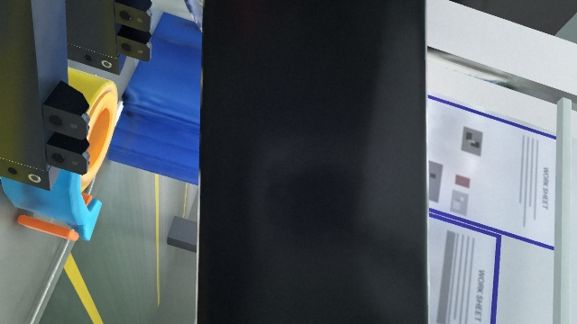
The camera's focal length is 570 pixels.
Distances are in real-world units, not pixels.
What is the distance between pixel (x=326, y=66) and pixel (x=362, y=133), measured point to point?

Approximately 10 millimeters

Is pixel (x=3, y=237) farther from the camera than pixel (x=206, y=95), or is it the other way around?

Pixel (x=3, y=237)

Quick one: depth of pixel (x=421, y=255)?

Approximately 71 millimeters

How far back from the lens is pixel (x=305, y=32)?

Approximately 74 millimeters

